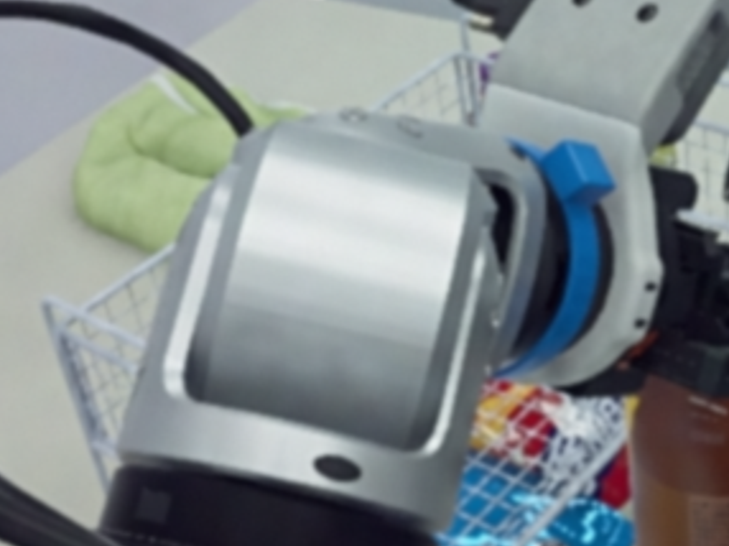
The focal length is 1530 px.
measured depth of pixel (646,31) (m): 0.366
measured depth of pixel (615,156) (m): 0.361
measured depth of pixel (105,258) (m): 1.073
measured depth of pixel (467,327) (m): 0.265
measured depth of pixel (172,65) (m): 0.346
measured depth of pixel (511,238) (m): 0.344
